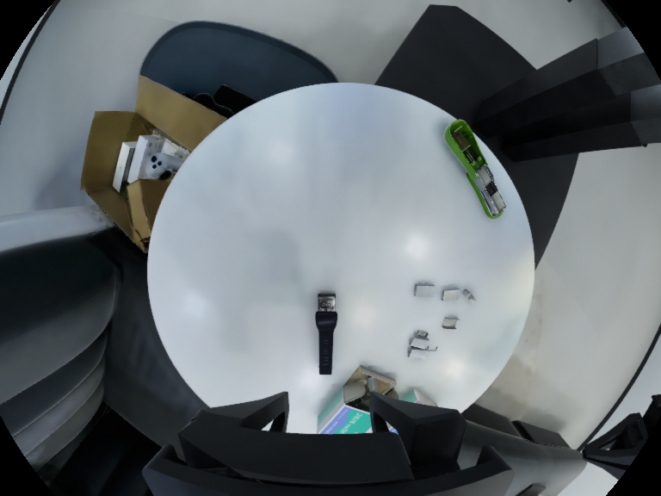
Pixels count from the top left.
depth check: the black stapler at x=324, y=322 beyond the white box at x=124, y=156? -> no
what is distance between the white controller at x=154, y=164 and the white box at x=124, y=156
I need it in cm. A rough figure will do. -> 10 cm
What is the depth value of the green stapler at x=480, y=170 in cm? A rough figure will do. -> 22 cm
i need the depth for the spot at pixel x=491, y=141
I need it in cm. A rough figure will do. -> 48 cm
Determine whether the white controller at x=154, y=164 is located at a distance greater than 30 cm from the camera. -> yes
